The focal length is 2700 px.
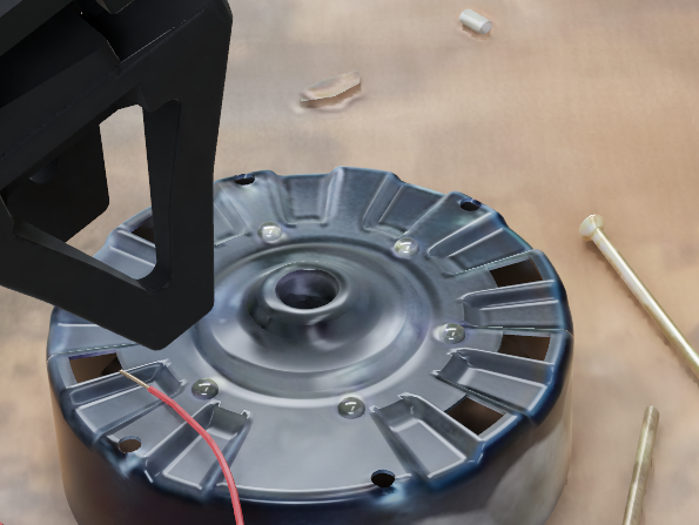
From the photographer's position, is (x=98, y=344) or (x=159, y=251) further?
(x=98, y=344)

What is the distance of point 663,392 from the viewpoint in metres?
0.751

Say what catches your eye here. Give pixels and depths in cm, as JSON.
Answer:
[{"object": "red wires", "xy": [210, 439], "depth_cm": 66.8}, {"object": "long thin metal rod", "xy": [644, 448], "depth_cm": 72.5}, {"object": "long brass bolt", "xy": [689, 354], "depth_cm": 75.5}]

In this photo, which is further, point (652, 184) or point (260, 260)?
point (652, 184)

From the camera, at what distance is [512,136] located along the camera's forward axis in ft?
2.782

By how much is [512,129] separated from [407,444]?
0.199m

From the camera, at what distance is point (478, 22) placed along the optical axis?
35.05 inches

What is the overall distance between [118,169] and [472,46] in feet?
0.424

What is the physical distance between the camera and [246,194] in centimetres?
75.5

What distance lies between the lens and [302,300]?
2.354 ft

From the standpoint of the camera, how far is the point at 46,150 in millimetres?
441

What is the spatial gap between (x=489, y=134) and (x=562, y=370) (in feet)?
0.558

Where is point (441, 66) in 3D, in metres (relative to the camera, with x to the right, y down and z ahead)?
(0.030, -0.064, 0.880)

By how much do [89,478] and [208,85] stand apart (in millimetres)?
251

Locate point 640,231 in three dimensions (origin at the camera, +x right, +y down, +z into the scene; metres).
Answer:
(0.087, -0.009, 0.808)

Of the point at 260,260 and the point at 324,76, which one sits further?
the point at 324,76

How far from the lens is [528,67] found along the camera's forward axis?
878 millimetres

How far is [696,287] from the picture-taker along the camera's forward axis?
787 mm
